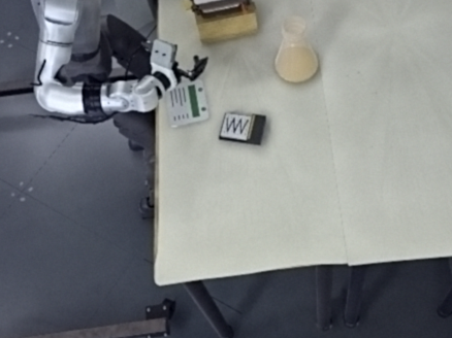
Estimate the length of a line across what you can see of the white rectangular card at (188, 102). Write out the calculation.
Physical size ≈ 9.4 cm
Edges: (167, 106), (206, 99)
Size in pixels = sqrt((206 - 167)^2 + (106 - 99)^2) = 40 px
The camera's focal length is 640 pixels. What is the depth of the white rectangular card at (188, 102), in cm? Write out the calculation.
Distance = focal length * physical size / size in pixels = 640 * 9.4 / 40 = 150.4 cm
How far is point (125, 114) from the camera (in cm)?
167.7
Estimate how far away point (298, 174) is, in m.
1.423
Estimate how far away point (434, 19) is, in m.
1.618
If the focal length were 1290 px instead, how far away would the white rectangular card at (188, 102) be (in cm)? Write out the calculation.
Distance = focal length * physical size / size in pixels = 1290 * 9.4 / 40 = 303.1 cm
